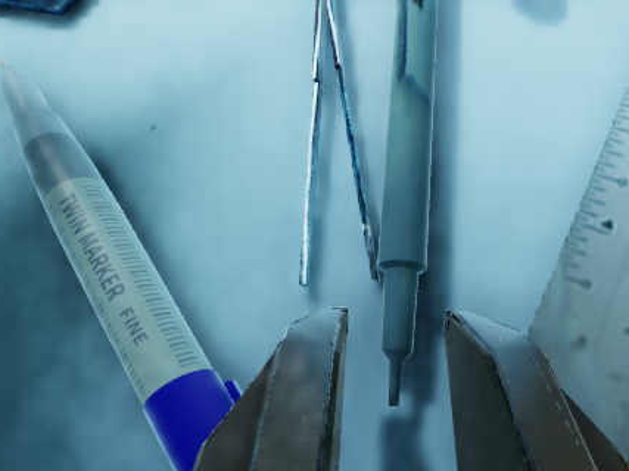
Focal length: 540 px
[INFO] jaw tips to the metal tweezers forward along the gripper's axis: 6 cm
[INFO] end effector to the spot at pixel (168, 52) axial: 8 cm
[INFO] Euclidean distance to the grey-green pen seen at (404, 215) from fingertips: 2 cm
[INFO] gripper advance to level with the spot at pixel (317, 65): 5 cm
